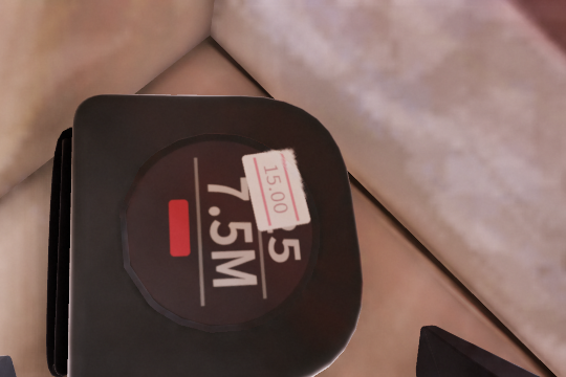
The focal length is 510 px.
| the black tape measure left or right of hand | Left. |
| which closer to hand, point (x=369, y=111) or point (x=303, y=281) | Point (x=303, y=281). |
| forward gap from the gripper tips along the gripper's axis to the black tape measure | 26 mm. |
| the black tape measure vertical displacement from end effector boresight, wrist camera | 11 mm up. |
